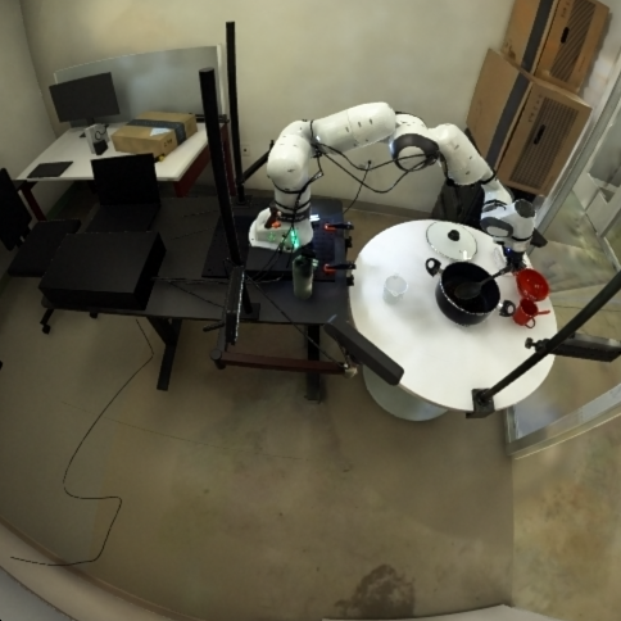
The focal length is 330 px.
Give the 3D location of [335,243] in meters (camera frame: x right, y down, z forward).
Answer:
(0.090, -0.246, 1.203)

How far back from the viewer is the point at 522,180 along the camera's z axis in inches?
50.17

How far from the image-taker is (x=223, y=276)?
1.098 meters

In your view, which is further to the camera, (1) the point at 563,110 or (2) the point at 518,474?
(2) the point at 518,474

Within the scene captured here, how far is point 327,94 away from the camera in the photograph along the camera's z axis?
1.792 metres

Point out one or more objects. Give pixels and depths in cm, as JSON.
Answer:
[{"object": "parcel", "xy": [167, 132], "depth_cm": 166.6}, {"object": "carton", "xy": [511, 102], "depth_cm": 108.4}, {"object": "bottle", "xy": [299, 267], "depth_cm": 93.8}, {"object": "glass pot lid", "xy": [449, 239], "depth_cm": 134.1}]

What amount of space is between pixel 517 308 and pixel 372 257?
62.0 centimetres

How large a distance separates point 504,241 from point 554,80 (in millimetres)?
930

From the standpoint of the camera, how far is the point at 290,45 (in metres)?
1.544

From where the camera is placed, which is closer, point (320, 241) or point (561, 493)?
point (320, 241)

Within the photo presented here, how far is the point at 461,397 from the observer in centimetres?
99.2

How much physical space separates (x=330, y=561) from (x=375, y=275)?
1336mm

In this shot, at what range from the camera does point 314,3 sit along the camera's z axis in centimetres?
129.8

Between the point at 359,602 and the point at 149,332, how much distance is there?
6.157 ft

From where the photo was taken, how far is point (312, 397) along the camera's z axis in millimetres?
1684

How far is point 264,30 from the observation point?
1.472 metres

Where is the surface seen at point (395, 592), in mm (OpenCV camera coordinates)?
(349, 1359, 1166)

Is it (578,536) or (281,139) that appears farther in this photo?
(578,536)
